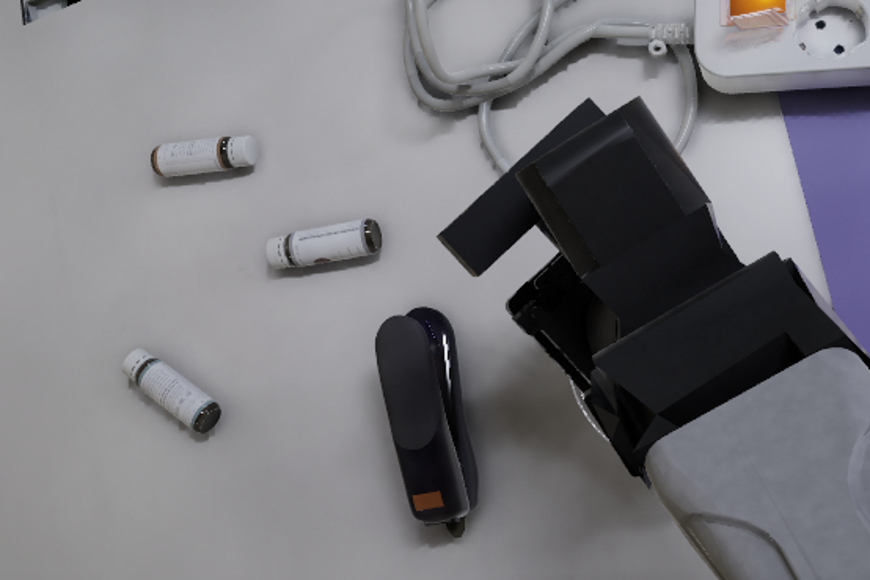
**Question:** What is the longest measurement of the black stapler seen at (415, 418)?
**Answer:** 12.8 centimetres.

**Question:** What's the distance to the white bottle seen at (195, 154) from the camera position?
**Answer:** 72.9 centimetres.

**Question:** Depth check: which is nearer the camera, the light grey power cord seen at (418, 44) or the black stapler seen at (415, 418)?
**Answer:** The black stapler.

